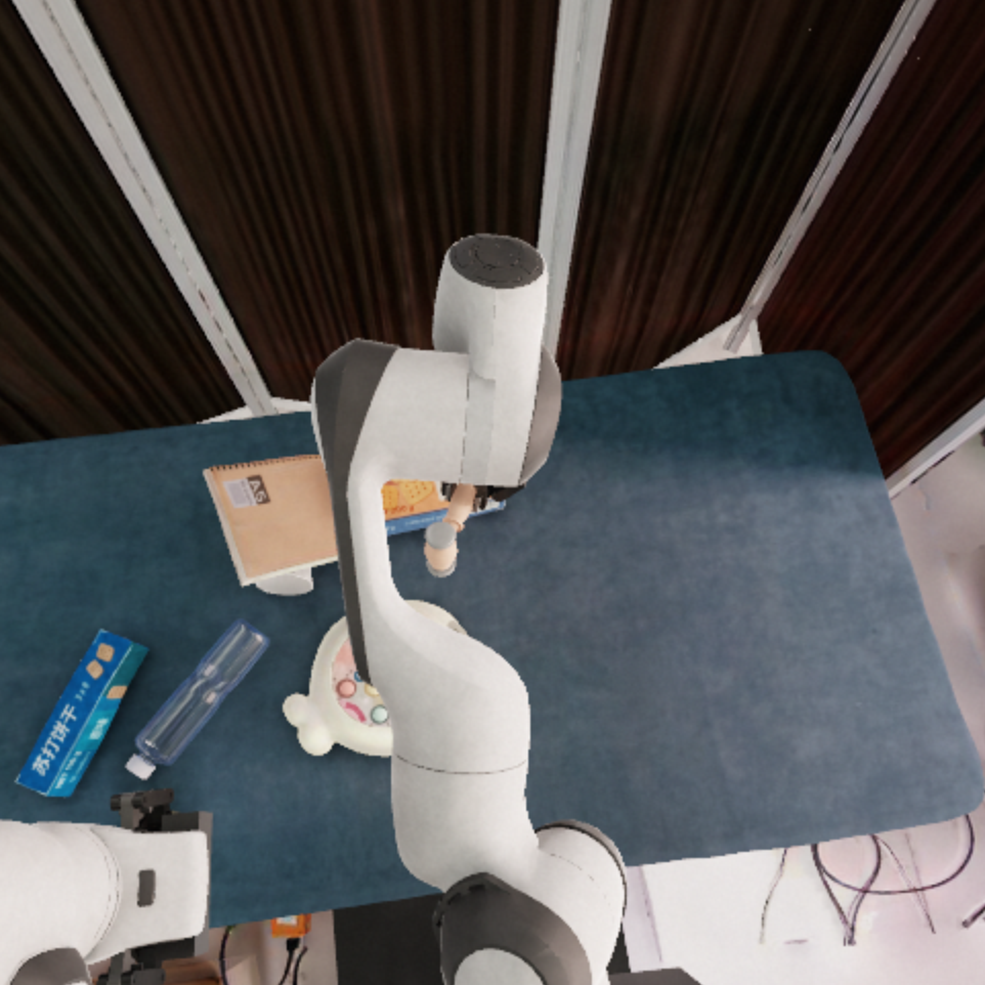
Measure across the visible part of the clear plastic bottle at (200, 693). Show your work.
Real size: about 21.1 cm
Endpoints: (145, 761), (253, 629)
Size in pixels = sqrt((253 - 145)^2 + (761 - 629)^2) = 171 px
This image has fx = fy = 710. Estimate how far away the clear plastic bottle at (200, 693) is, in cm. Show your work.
Depth = focal length * real size / size in pixels = 710 * 21.1 / 171 = 87.6 cm
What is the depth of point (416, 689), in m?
0.522
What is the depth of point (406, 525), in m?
0.997
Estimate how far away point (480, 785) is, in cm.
52.5
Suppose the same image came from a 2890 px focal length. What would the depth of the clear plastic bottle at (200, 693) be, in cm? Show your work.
Depth = focal length * real size / size in pixels = 2890 * 21.1 / 171 = 356.6 cm
